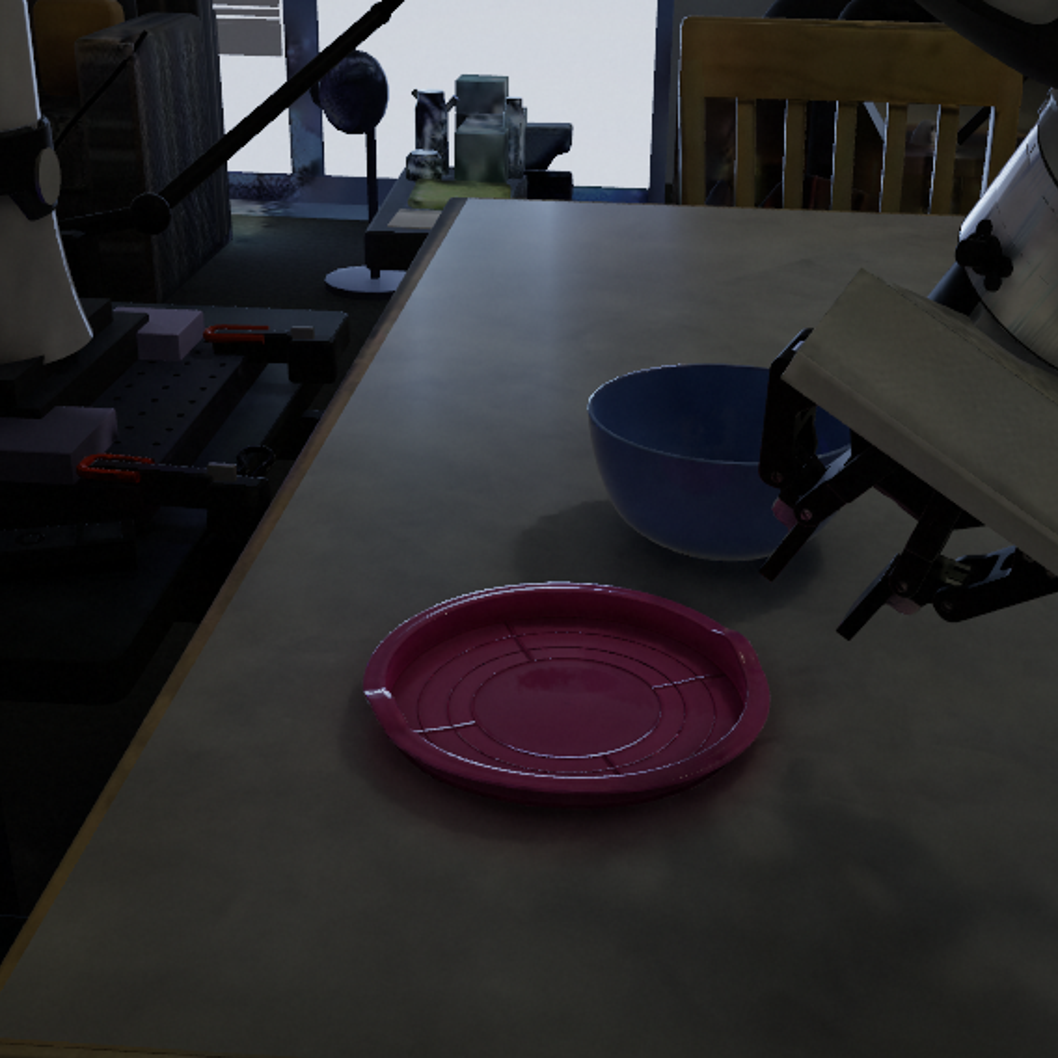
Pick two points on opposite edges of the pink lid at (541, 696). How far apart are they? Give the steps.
Real size ≈ 17.2 cm
Edge pixels: (365, 696), (769, 696)
Apparent size = 769 - 365 = 404 px
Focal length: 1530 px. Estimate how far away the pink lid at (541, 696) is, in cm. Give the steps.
Depth = focal length × real size / apparent size = 1530 × 17.2 / 404 = 65.1 cm
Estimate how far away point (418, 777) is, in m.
0.62
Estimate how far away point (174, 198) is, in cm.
124.3
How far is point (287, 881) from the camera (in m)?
0.56
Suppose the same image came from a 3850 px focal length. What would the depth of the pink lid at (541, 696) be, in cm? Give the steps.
Depth = focal length × real size / apparent size = 3850 × 17.2 / 404 = 163.9 cm
